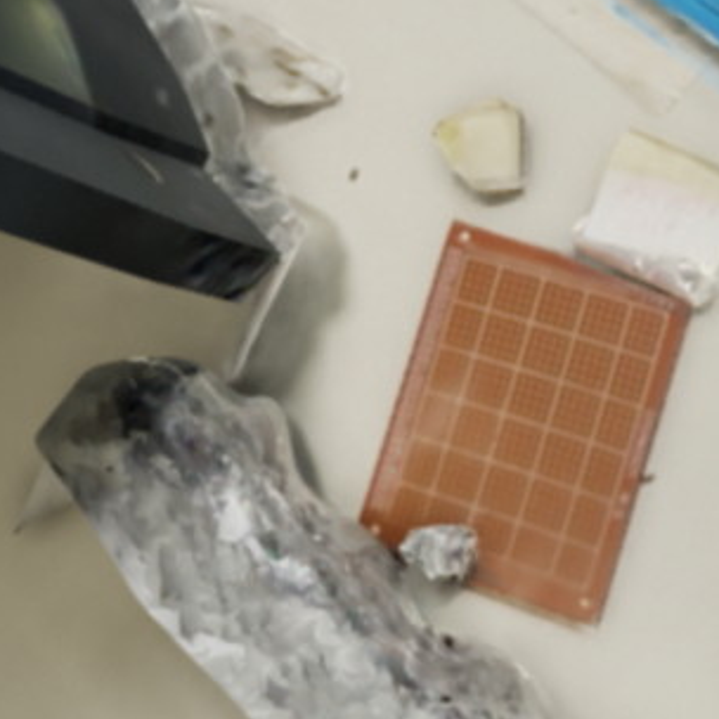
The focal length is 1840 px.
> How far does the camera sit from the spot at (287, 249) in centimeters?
About 47.7 cm.
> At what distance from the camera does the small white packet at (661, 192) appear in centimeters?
About 47.4 cm.
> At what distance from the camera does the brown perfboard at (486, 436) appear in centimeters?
About 48.9 cm.
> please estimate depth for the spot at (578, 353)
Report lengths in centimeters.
About 48.1 cm.
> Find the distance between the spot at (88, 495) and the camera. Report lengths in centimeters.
About 46.0 cm.
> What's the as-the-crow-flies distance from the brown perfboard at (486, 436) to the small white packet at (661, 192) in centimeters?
About 7.9 cm.
